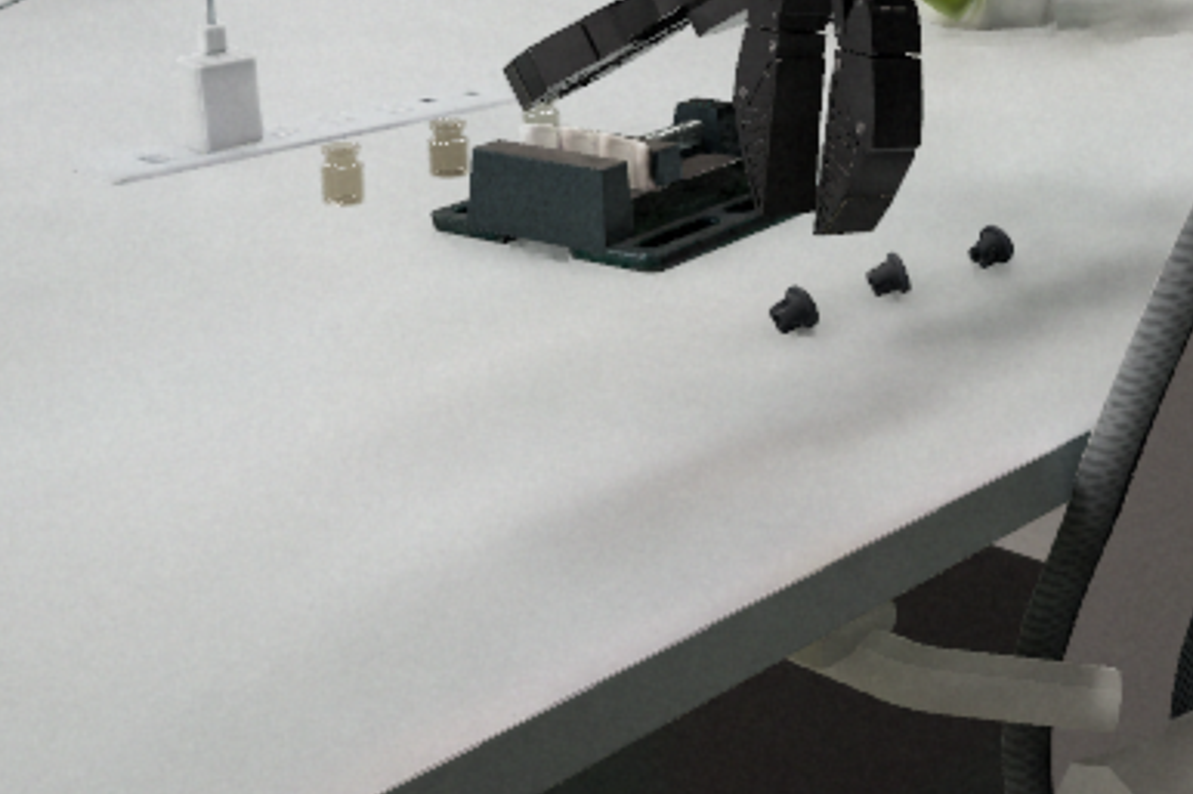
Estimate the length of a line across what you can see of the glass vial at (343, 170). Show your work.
True size ≈ 3.2 cm
Edge pixels: (343, 142), (343, 206)
Size in the image = 206 - 142 = 64 px
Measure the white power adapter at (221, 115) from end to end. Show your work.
True size ≈ 5.2 cm
Edge pixels: (215, 55), (225, 150)
Size in the image = √((225 - 215)² + (150 - 55)²) = 96 px
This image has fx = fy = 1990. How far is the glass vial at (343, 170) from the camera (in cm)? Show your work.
Depth = focal length · true size / size in the image = 1990 · 3.2 / 64 = 99.5 cm
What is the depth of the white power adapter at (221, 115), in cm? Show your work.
Depth = focal length · true size / size in the image = 1990 · 5.2 / 96 = 107.8 cm
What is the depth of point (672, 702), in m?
0.558
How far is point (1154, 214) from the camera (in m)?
0.989
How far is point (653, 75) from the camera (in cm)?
131.7
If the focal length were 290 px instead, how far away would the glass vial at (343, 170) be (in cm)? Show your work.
Depth = focal length · true size / size in the image = 290 · 3.2 / 64 = 14.5 cm
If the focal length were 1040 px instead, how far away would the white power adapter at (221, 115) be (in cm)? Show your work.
Depth = focal length · true size / size in the image = 1040 · 5.2 / 96 = 56.3 cm
